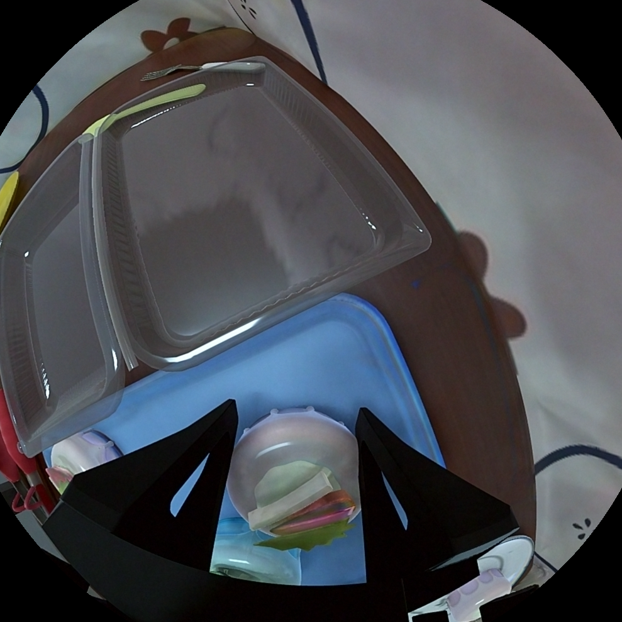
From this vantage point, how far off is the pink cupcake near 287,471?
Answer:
3.3 in
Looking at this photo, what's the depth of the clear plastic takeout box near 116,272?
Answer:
3.7 in
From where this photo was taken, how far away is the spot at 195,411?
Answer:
4.8 in
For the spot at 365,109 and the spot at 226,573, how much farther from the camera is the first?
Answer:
3.0 in
